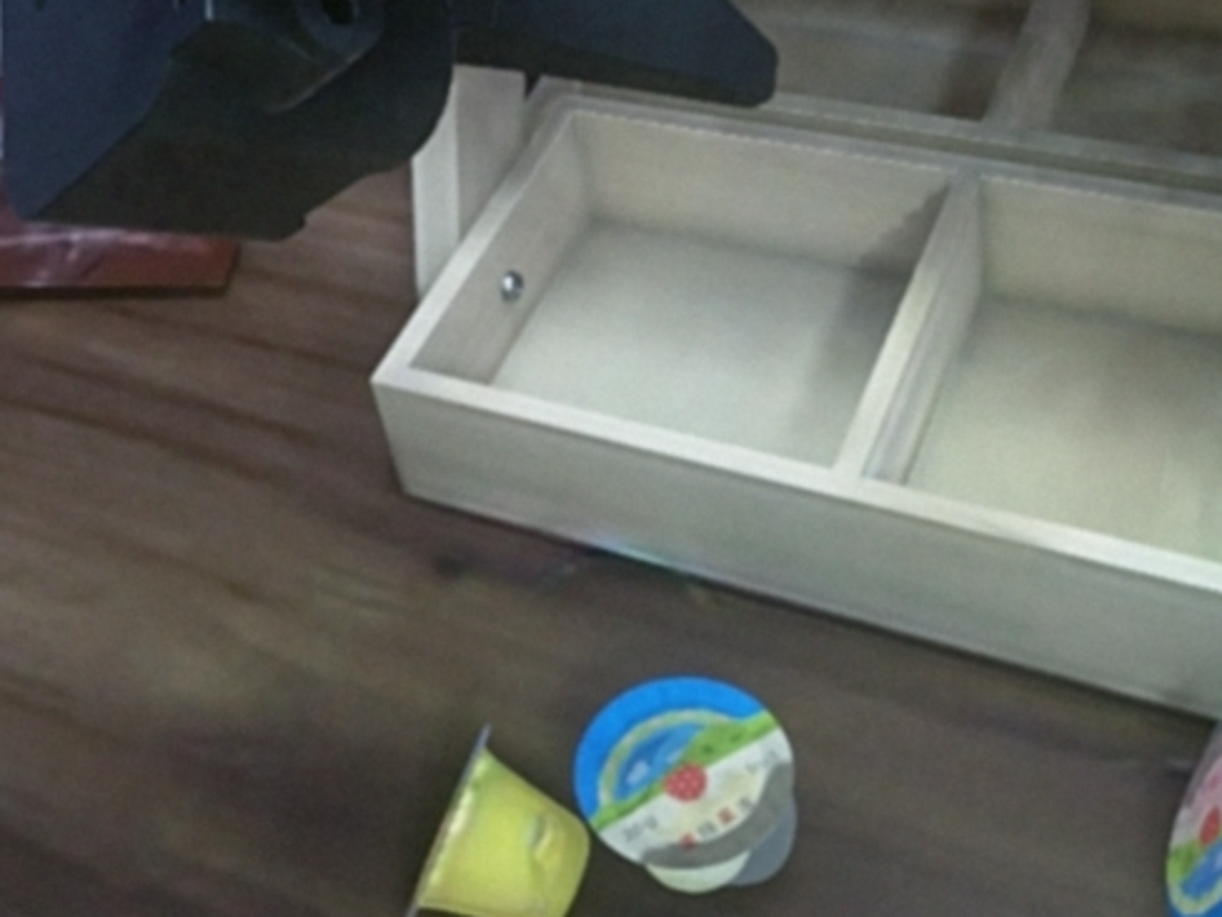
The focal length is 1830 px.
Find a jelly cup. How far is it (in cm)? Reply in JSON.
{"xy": [702, 808], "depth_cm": 40.8}
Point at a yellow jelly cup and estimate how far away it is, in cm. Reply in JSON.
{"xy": [484, 828], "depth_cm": 41.2}
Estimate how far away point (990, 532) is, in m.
0.432
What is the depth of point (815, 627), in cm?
47.9
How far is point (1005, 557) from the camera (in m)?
0.435
